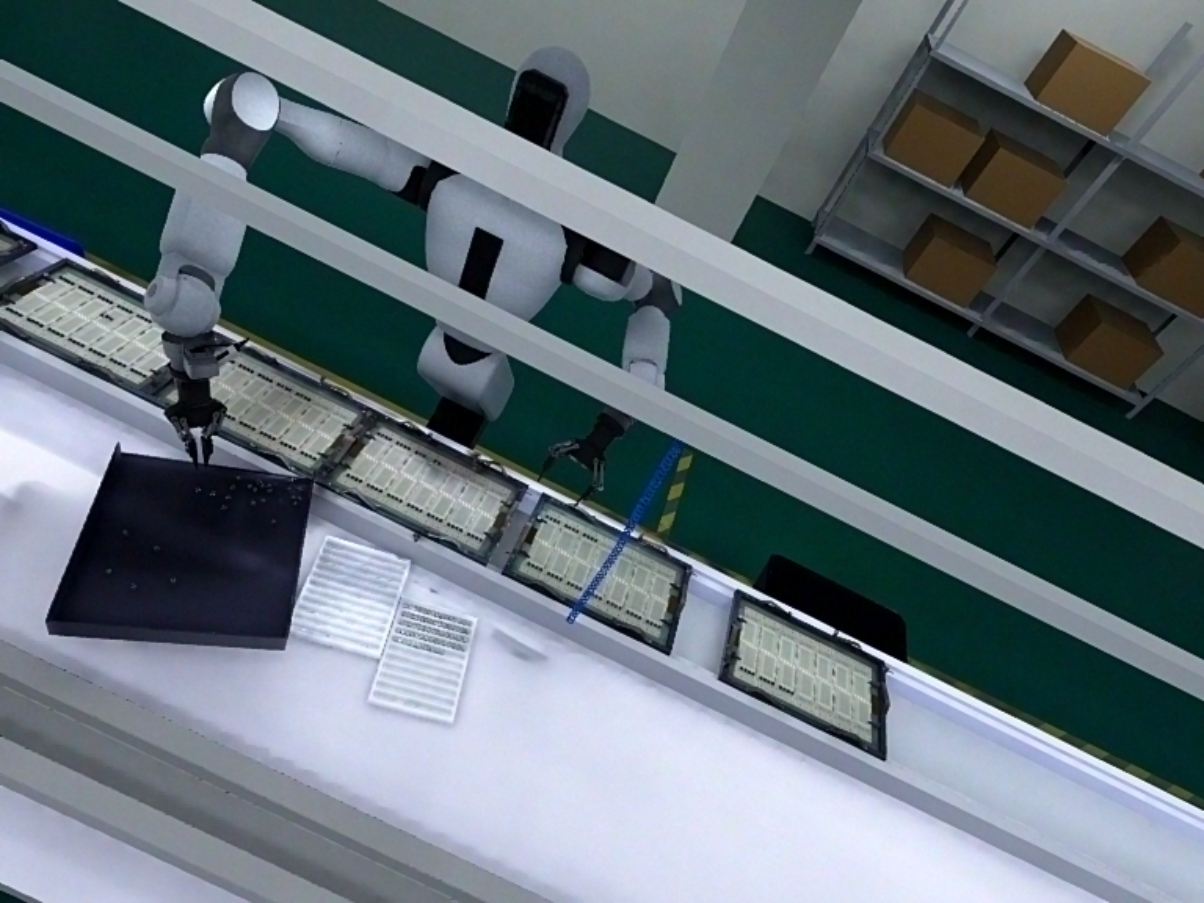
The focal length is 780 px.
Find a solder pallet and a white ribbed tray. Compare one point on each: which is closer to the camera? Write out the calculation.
Solder pallet: pixel (765, 609), depth ≈ 170.9 cm
White ribbed tray: pixel (403, 673), depth ≈ 135.6 cm
Compare the depths: 135.6 < 170.9
Closer to the camera: white ribbed tray
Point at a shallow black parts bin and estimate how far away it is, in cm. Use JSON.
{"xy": [245, 588], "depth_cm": 129.2}
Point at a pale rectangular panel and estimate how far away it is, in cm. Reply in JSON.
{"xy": [250, 398], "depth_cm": 158.9}
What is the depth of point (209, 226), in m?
1.222
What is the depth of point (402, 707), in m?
1.309
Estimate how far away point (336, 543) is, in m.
1.482
